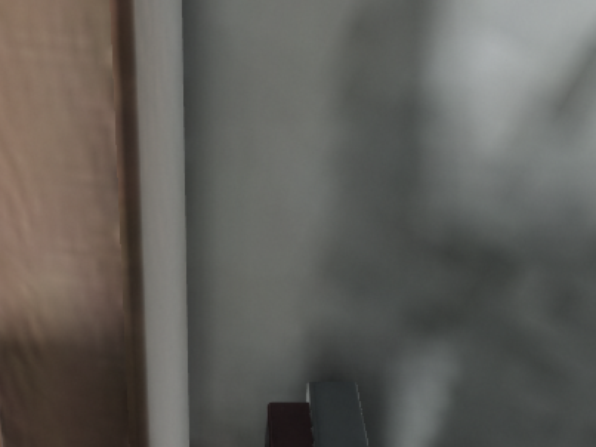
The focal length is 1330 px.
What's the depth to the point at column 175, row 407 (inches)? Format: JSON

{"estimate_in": 4}

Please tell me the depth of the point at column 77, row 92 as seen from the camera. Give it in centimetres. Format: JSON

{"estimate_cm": 8}

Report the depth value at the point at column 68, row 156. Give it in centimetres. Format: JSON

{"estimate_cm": 9}

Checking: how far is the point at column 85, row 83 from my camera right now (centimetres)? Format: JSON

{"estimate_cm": 8}

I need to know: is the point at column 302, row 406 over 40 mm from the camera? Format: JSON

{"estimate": true}

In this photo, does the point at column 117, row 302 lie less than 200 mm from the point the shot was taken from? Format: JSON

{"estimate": true}

